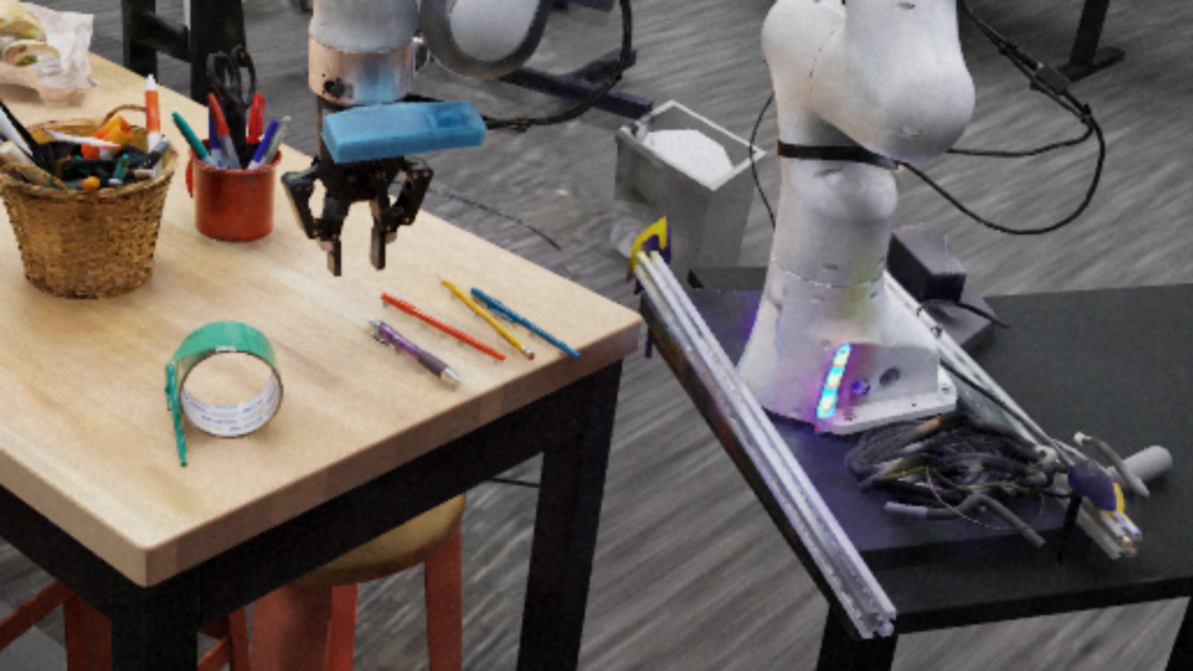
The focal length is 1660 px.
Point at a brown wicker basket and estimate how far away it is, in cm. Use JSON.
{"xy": [56, 224], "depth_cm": 146.8}
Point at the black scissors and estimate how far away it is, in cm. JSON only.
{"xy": [233, 66], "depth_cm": 166.4}
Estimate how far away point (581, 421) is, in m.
1.630
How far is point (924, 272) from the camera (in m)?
1.876
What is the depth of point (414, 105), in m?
1.405
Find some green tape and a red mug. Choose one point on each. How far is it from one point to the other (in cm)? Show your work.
Green tape: at (193, 407), depth ≈ 135.1 cm
Red mug: at (244, 210), depth ≈ 163.6 cm
Offset across the image ≈ 19.0 cm
Depth offset = 163.6 - 135.1 = 28.5 cm
Total distance = sqrt(offset across the image^2 + depth offset^2) = sqrt(19.0^2 + 28.5^2) = 34.3 cm
